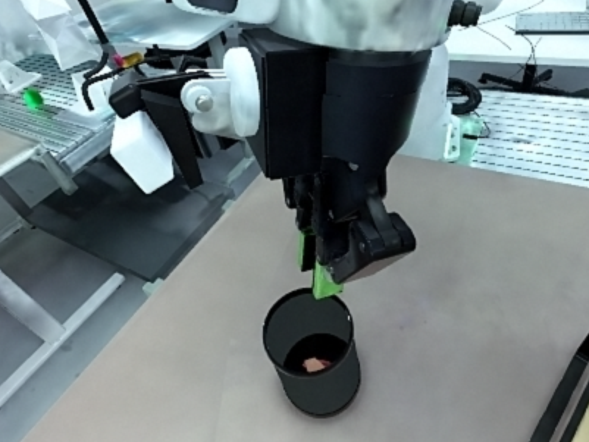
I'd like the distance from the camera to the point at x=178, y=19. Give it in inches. 63.5 in, roughly.
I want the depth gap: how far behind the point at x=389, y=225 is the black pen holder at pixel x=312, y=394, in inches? by 5.8 in
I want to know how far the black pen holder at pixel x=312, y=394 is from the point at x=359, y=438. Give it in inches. About 2.7 in apart.
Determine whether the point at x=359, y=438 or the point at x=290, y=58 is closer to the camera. Should be the point at x=290, y=58.
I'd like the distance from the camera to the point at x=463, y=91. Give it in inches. Roughly 37.3 in.
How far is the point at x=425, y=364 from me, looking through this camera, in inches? Its depth is about 15.3 in.
